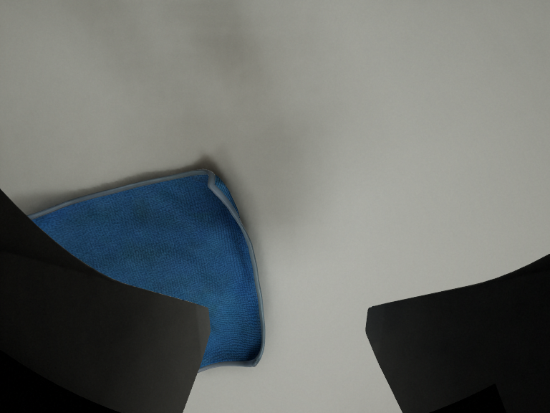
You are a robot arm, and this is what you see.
Query: Quick sanity check: is point <424, 64> closer than 4 inches to the end effector tips? Write 1 for yes and 0 for no.
Result: 0
Query: Estimate how far point <539, 192> sits to the left or right of the gripper tips. I need it in inches. A rough figure will do. Say it as you would aloud.
Result: right by eight inches
Query: Find the depth of point <539, 192>. I need it in inches. A rough figure will do. Say it as you would aloud.
Result: nine inches
Query: What is the fingertip distance to point <397, 295>? I need it in inches. A rough figure will do. Say it as you would aloud.
Result: six inches
Query: To line the tool tip up with point <539, 192>, do you move up or down in the image?
Result: up
